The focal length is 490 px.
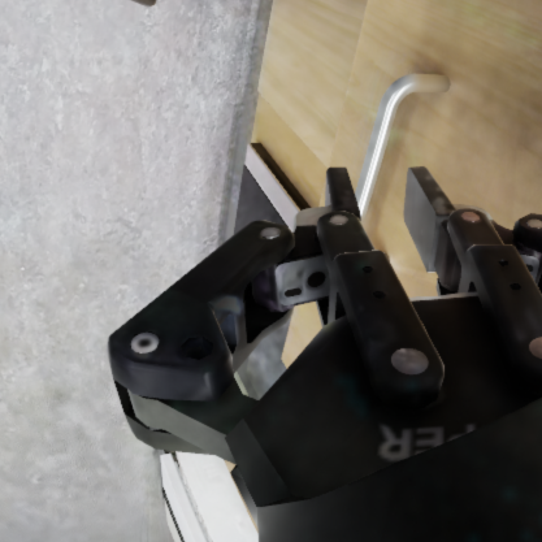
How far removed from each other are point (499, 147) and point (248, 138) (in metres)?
0.858

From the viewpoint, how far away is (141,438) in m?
0.100

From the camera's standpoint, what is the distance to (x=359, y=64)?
25.0 centimetres

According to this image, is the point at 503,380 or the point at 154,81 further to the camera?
the point at 154,81

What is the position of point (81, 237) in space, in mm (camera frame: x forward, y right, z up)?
(1081, -436, 62)

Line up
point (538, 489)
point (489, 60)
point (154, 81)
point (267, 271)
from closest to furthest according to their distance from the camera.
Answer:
1. point (538, 489)
2. point (267, 271)
3. point (489, 60)
4. point (154, 81)

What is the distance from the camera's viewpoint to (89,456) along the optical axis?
1.739 meters

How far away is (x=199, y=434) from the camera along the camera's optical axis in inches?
3.49

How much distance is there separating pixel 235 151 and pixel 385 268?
3.302 feet

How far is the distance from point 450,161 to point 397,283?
0.425ft

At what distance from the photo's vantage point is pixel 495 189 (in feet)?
0.599

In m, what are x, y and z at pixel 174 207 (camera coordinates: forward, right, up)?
(1.125, -0.224, 0.143)

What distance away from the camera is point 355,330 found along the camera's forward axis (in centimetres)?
9.1

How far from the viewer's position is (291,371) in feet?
0.293

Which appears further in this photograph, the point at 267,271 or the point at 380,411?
the point at 267,271

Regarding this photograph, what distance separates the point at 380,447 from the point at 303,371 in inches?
0.84

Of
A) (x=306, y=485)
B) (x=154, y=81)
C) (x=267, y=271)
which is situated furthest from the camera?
(x=154, y=81)

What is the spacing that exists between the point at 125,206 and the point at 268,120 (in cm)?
40.7

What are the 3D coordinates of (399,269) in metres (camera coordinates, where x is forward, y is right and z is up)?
(0.253, 0.067, -0.001)

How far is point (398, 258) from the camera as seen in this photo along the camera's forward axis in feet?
0.827

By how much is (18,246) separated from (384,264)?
110.6 centimetres

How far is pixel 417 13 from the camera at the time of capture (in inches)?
7.85

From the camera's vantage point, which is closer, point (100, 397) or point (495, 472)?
point (495, 472)
